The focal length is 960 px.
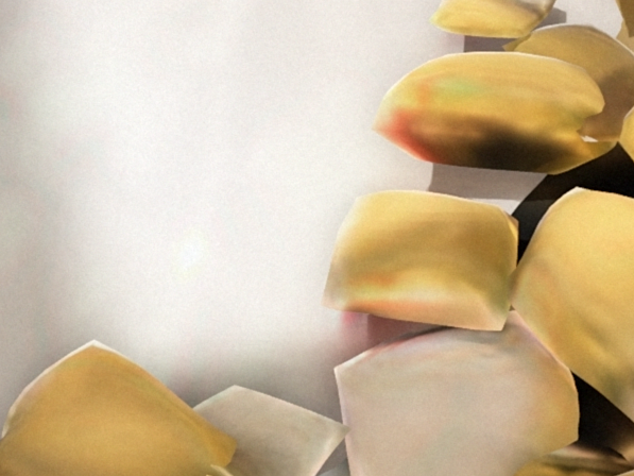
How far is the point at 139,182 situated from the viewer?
0.589 feet

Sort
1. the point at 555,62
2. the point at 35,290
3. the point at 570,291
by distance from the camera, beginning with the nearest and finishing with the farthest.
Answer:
1. the point at 570,291
2. the point at 555,62
3. the point at 35,290

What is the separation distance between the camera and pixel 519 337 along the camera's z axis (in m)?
0.143

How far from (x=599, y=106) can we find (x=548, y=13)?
2.7 cm

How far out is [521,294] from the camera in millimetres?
137

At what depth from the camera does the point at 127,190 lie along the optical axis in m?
0.179

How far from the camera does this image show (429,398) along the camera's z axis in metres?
0.140

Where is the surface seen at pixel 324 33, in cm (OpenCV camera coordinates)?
(0.1, -3.9, 18.4)

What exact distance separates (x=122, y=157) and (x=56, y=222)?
0.017 m

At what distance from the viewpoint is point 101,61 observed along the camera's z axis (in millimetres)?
193

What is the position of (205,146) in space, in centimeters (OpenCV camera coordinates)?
(-2.1, -1.7, 18.0)

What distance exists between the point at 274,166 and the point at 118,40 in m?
0.045

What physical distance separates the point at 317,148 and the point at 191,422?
56mm

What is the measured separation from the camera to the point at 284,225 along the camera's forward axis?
0.169 metres

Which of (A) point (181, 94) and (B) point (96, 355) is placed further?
(A) point (181, 94)

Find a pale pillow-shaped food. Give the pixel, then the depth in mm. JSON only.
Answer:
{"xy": [424, 417], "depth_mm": 139}

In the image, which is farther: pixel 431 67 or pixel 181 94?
pixel 181 94

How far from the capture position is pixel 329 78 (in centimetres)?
18.0
